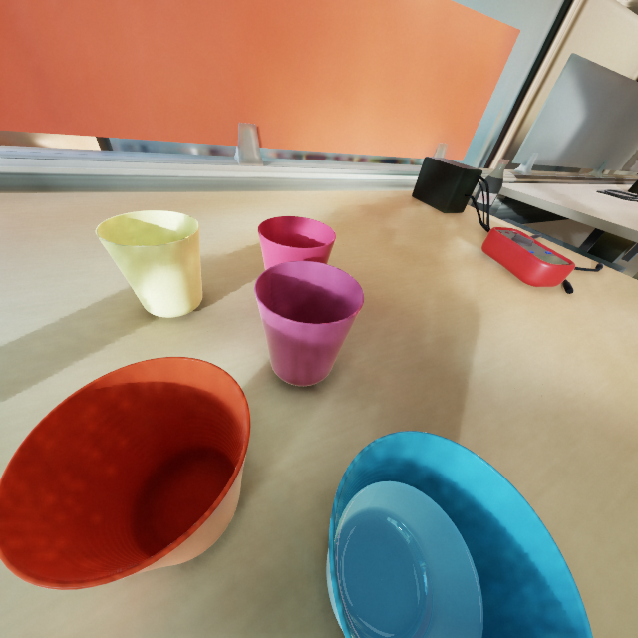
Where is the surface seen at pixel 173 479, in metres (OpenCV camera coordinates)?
(-0.089, 0.098, 0.154)

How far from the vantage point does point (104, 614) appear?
11.5 cm

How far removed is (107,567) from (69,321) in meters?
0.240

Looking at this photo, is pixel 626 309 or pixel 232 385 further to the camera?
pixel 626 309

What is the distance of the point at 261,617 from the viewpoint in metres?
0.120

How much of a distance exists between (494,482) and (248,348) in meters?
0.201

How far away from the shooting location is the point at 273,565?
0.438ft

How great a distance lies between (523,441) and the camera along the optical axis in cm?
20.5

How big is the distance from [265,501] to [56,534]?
96 millimetres

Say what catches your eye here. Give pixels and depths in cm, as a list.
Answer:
- black box (455, 180): 61.1 cm
- orange plastic cup (173, 433): 14.8 cm
- purple plastic cup (315, 326): 15.1 cm
- pale yellow plastic cup (173, 245): 20.4 cm

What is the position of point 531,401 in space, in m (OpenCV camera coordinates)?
(0.199, 0.077, 0.236)

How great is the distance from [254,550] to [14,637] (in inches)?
3.95

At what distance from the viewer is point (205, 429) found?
0.152 m

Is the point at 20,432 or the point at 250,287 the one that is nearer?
the point at 20,432

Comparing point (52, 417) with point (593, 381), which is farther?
point (593, 381)

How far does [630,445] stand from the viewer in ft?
0.701

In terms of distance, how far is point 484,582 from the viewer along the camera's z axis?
0.103 meters

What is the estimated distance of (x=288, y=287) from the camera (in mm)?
213
